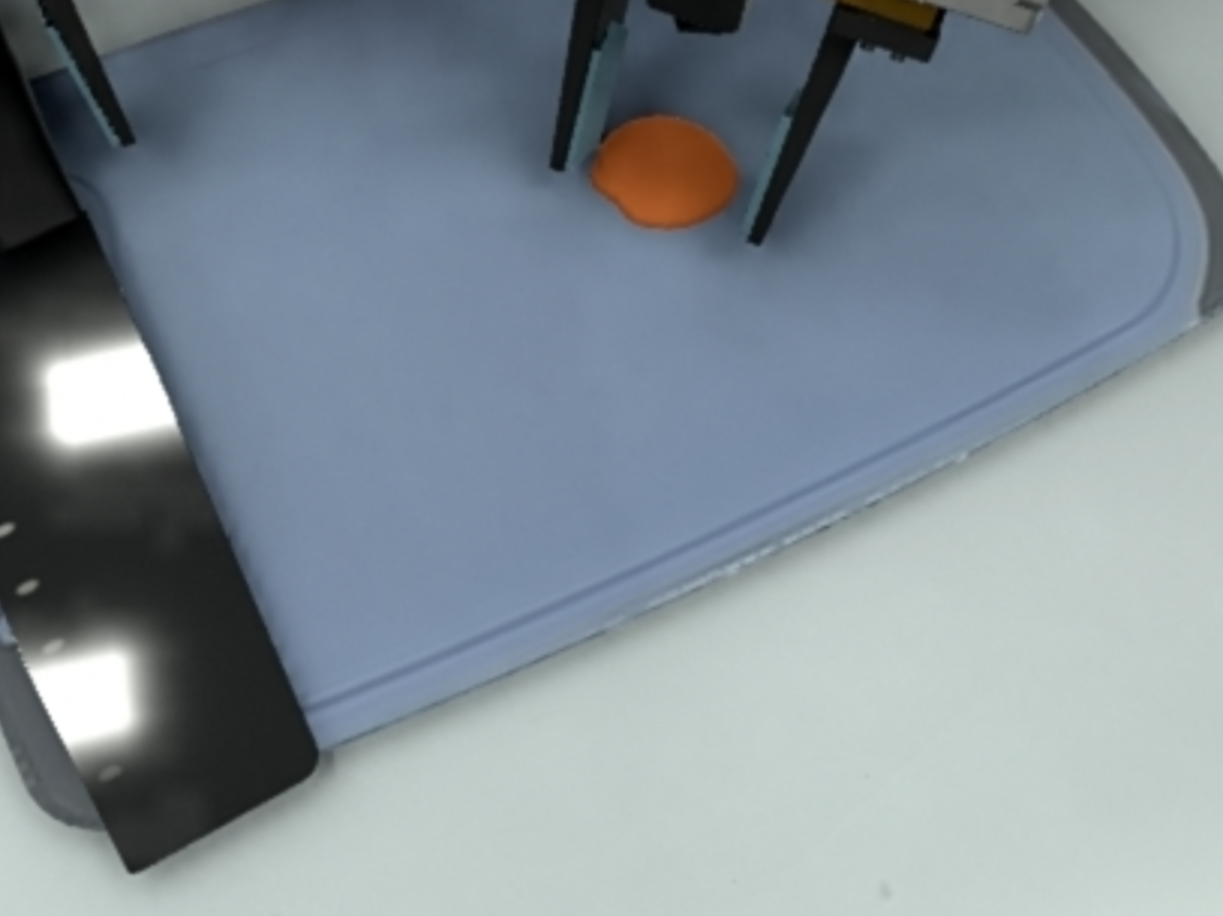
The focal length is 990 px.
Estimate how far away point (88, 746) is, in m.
0.234
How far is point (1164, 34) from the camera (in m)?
0.367
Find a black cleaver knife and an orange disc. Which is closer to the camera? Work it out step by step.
Black cleaver knife: pixel (70, 506), depth ≈ 25.8 cm
Orange disc: pixel (638, 178), depth ≈ 31.4 cm
Compare the depths: 25.8 < 31.4
Closer: black cleaver knife
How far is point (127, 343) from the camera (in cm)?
27.8
